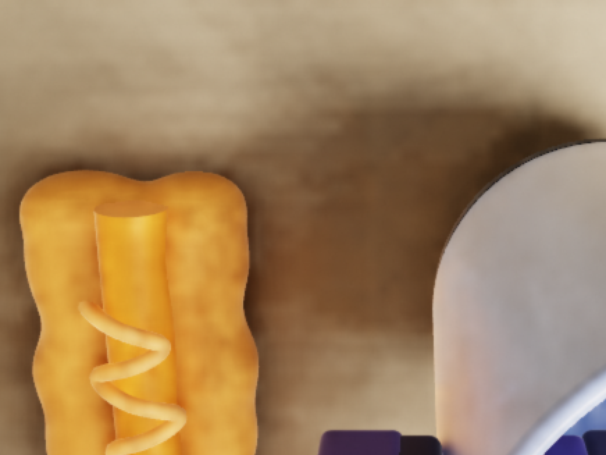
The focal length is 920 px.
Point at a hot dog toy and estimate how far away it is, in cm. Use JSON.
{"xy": [92, 240], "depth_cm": 20.6}
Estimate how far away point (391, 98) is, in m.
0.22
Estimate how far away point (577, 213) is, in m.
0.14
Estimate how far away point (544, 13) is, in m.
0.22
